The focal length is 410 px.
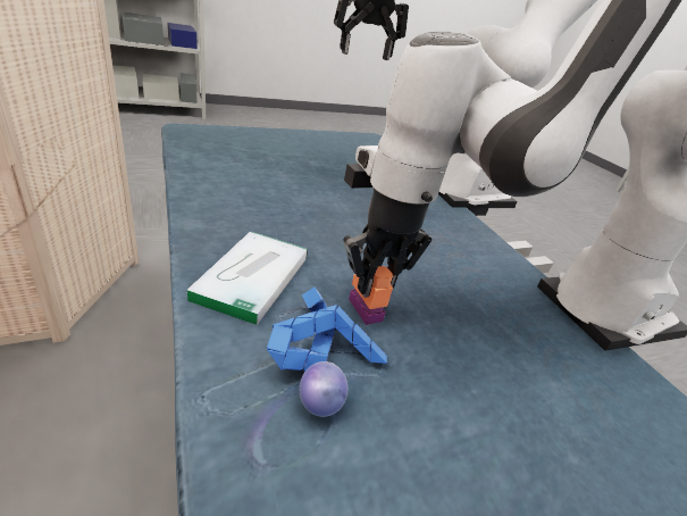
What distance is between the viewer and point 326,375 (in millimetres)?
464

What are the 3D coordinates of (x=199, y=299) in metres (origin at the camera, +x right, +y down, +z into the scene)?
(-0.209, 0.060, 0.602)

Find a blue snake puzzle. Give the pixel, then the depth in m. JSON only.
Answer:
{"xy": [332, 316], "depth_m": 0.546}

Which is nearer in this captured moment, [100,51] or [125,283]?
[100,51]

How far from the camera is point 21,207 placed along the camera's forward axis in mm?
1148

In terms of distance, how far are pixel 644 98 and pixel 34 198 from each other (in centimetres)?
144.1

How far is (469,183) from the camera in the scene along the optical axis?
3.434ft

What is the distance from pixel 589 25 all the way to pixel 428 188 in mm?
210

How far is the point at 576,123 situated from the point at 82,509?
129.9cm

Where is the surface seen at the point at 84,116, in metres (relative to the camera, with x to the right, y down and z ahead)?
(-0.822, -0.449, 1.330)

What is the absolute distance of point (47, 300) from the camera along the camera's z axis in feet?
4.340

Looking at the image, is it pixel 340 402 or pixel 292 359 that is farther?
pixel 292 359

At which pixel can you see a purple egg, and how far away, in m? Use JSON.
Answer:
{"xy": [332, 382], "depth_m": 0.460}

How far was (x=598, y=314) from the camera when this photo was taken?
68.6cm

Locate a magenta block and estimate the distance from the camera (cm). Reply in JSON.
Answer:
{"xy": [367, 317], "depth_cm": 62.3}

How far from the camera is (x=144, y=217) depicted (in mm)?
2150

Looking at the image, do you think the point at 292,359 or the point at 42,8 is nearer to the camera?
the point at 292,359

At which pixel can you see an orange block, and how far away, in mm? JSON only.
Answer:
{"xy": [378, 290], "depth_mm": 596}

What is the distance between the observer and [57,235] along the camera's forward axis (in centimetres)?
130.4

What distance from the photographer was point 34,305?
131.8 centimetres

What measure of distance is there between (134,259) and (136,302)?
10.13 inches
